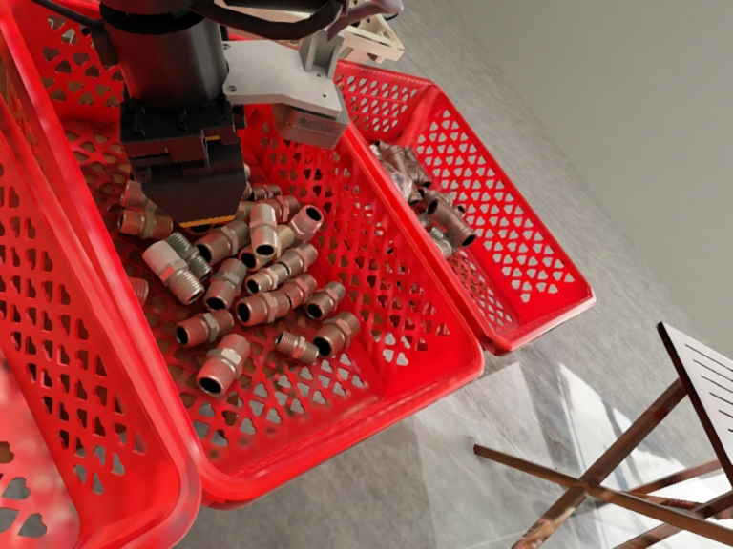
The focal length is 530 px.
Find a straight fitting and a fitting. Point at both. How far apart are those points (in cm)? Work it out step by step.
Straight fitting: at (267, 243), depth ~ 39.9 cm
Fitting: at (194, 328), depth ~ 34.5 cm
Offset across the image ~ 6.9 cm
Depth offset = 39.9 - 34.5 = 5.4 cm
Distance = sqrt(offset across the image**2 + depth offset**2) = sqrt(6.9**2 + 5.4**2) = 8.8 cm
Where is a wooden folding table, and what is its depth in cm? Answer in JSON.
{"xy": [687, 357], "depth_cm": 100.9}
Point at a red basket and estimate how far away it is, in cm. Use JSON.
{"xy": [450, 371], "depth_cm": 39.4}
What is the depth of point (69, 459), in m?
0.263
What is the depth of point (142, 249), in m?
0.378
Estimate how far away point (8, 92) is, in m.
0.360
